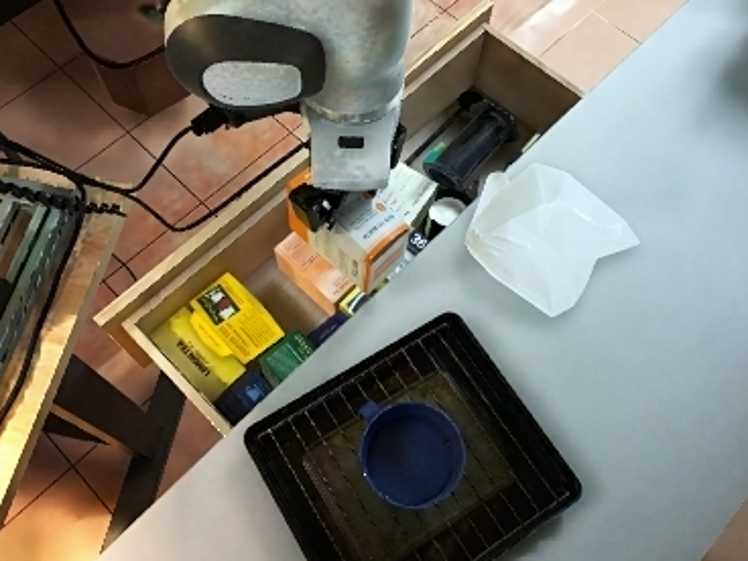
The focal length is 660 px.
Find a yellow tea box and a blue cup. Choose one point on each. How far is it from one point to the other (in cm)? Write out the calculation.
Yellow tea box: at (218, 370), depth ≈ 91.6 cm
Blue cup: at (417, 456), depth ≈ 71.1 cm
Difference in the image plane ≈ 27.1 cm
Depth difference = 91.6 − 71.1 = 20.5 cm
Total distance = √(difference in the image plane² + depth difference²) = √(27.1² + 20.5²) = 34.0 cm
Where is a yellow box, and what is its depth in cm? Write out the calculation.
Pixel: (220, 312)
Edge pixels: (212, 349), (258, 303)
Size in pixels = √((258 − 212)² + (349 − 303)²) = 65 px
True size ≈ 9.4 cm
Depth = focal length × true size / size in pixels = 660 × 9.4 / 65 = 95.4 cm
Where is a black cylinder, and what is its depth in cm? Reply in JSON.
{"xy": [488, 118], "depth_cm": 110.5}
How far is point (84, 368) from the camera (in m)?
1.10
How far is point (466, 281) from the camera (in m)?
0.83
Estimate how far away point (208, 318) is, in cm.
94.5
